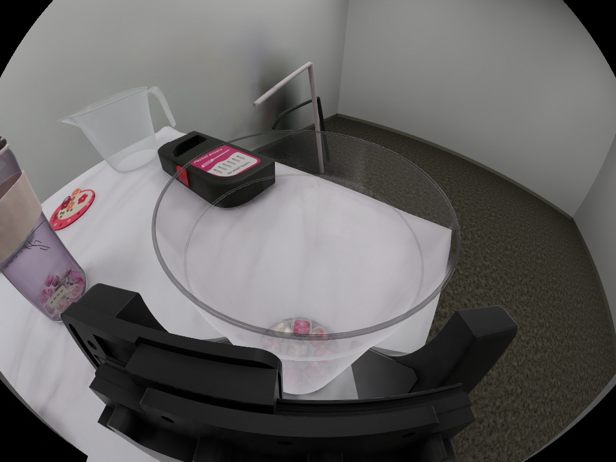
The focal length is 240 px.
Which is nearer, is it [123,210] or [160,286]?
[160,286]

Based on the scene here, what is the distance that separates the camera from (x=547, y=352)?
2.514 ft

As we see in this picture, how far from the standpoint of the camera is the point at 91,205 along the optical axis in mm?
286

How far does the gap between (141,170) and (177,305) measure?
32.3cm

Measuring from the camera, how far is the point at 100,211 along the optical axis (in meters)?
0.28

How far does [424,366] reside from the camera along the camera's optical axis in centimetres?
6.0

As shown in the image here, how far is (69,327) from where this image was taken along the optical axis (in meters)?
0.04

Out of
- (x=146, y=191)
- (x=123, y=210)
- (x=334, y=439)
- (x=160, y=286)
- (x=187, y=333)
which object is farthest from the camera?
(x=146, y=191)

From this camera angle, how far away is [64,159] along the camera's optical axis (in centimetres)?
71.0

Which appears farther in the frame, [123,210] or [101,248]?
[123,210]

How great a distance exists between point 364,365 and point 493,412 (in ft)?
4.04

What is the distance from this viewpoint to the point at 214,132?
1.60 meters

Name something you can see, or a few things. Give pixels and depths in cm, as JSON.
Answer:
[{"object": "red patterned coaster", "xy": [75, 203], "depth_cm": 28.4}, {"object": "clear cup", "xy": [271, 192], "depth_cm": 10.7}, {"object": "clear measuring jug", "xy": [116, 124], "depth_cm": 28.0}]

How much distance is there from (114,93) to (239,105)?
1030mm

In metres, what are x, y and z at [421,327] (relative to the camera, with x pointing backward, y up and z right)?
(-0.186, -0.088, 0.104)

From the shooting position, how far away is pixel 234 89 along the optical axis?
5.069 ft

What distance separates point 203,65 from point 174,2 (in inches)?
20.31

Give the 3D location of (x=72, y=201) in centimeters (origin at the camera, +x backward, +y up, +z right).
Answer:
(-28.7, 5.5, -44.5)
